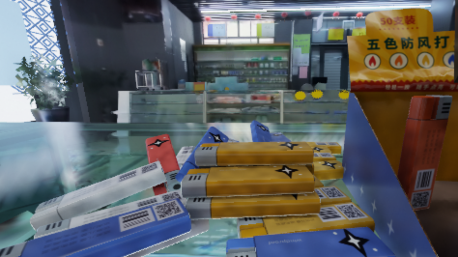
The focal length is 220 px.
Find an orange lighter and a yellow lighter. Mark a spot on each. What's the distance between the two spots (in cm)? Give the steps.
Orange lighter: pixel (417, 142), depth ≈ 14.3 cm
Yellow lighter: pixel (260, 185), depth ≈ 13.2 cm
Offset across the image ≈ 10.8 cm
Depth offset = 14.3 − 13.2 = 1.1 cm
Straight-line distance = √(offset across the image² + depth offset²) = √(10.8² + 1.1²) = 10.9 cm
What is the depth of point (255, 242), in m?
0.113
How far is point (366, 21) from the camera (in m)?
0.208
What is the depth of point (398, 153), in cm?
20.6
